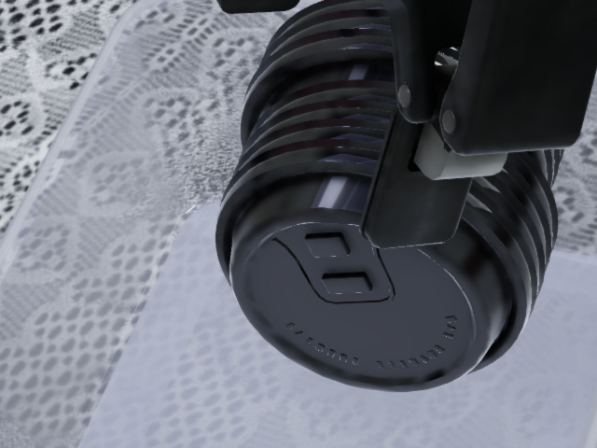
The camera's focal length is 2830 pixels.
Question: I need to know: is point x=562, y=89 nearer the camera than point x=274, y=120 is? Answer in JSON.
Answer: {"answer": true}

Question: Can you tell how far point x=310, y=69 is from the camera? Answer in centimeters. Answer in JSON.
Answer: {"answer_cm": 71.6}

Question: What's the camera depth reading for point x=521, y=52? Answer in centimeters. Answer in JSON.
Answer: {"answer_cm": 56.9}

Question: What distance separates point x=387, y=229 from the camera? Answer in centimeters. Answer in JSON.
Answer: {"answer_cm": 62.3}

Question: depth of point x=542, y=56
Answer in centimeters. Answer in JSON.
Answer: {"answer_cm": 57.2}

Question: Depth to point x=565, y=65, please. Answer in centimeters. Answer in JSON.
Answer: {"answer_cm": 57.6}

